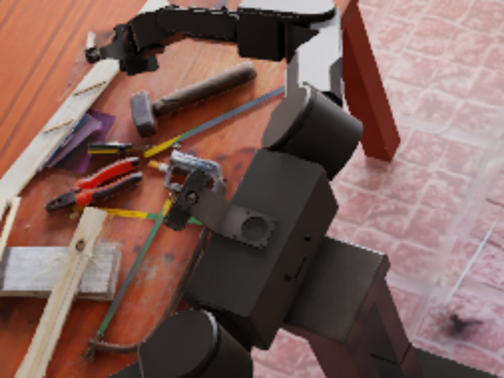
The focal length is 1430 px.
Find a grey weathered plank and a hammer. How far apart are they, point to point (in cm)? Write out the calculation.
Grey weathered plank: at (24, 269), depth ≈ 273.5 cm
Hammer: at (234, 80), depth ≈ 280.5 cm
Difference in the image plane ≈ 54.9 cm
Depth difference = 280.5 − 273.5 = 7.0 cm
Distance = √(difference in the image plane² + depth difference²) = √(54.9² + 7.0²) = 55.3 cm
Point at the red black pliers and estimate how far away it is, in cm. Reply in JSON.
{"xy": [82, 197], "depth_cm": 278.9}
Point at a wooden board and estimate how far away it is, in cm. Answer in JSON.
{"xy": [50, 327], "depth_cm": 264.6}
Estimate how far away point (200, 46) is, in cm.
292.0
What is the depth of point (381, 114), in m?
3.433
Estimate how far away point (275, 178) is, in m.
2.105
